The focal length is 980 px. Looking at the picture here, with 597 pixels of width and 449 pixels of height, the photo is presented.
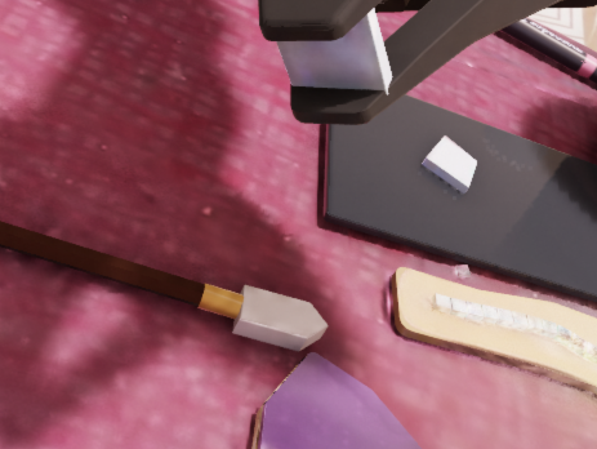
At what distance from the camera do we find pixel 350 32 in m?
0.167

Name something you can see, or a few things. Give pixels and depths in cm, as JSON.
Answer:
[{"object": "black rectangular slab", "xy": [522, 235], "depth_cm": 34.6}, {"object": "black marker pen", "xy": [553, 44], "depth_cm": 44.9}, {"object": "white tile", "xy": [454, 163], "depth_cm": 35.3}]

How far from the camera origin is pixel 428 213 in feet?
1.093

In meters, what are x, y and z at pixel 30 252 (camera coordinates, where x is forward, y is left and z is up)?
(0.260, 0.070, -0.007)

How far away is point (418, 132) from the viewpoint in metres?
0.364

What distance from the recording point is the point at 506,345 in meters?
0.307

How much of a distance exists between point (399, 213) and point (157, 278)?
96 mm

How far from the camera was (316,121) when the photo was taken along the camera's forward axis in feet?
0.577

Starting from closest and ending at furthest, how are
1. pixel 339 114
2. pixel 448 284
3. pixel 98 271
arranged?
pixel 339 114, pixel 98 271, pixel 448 284

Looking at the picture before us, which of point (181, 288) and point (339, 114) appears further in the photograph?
point (181, 288)

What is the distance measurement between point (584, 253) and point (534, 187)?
1.30 inches

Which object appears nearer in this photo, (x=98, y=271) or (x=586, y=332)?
(x=98, y=271)

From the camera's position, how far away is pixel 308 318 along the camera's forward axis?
27.6 cm

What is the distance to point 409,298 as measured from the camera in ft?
0.999

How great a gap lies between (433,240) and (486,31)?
0.142 metres

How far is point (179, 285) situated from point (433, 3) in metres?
0.115

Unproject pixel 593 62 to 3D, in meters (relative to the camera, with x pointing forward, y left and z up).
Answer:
(0.451, -0.137, 0.075)

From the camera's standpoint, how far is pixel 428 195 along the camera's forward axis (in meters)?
0.340
